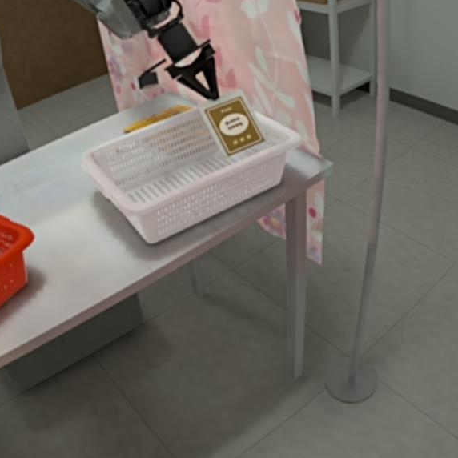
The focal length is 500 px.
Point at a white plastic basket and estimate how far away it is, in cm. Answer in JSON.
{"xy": [147, 214], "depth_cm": 80.7}
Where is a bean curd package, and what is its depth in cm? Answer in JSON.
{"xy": [239, 126], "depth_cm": 90.1}
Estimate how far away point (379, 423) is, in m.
1.195
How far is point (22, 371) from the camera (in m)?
1.426
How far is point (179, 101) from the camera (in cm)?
135.2
